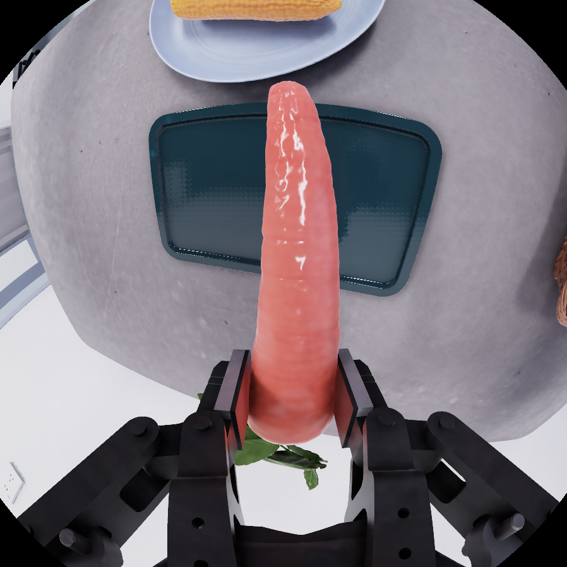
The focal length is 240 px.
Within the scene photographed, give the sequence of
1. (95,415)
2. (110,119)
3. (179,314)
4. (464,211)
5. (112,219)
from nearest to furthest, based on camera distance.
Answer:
(464,211) → (110,119) → (112,219) → (179,314) → (95,415)

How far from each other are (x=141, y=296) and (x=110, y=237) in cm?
10.4

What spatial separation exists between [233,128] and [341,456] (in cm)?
55.8

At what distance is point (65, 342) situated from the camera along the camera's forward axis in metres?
0.563

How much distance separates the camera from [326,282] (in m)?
0.070

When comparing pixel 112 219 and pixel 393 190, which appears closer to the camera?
pixel 393 190

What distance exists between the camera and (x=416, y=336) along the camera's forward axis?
245mm

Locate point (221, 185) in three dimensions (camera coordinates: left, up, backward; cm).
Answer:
(5.7, 9.1, -20.6)

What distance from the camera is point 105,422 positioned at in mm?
391

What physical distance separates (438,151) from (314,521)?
21.68 inches

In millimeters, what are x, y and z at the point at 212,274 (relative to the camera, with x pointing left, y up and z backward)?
(82, 10, -270)

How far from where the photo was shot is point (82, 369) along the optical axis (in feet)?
1.629

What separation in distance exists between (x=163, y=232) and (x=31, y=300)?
3.933 feet

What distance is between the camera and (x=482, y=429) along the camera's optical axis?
0.324 meters

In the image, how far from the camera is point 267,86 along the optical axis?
0.493 ft

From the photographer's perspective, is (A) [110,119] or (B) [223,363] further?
(A) [110,119]

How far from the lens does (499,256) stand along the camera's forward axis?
169mm
